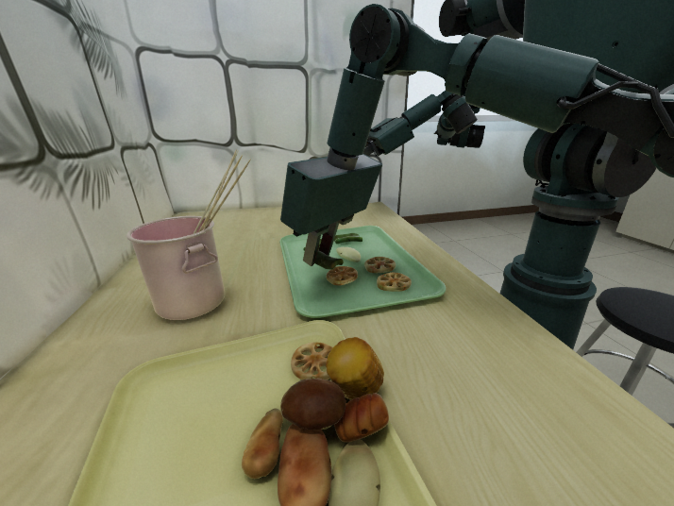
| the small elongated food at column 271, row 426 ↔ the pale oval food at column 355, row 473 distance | 7.4cm |
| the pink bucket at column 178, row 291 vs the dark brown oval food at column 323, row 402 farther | the pink bucket |
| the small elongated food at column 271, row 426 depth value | 23.9cm |
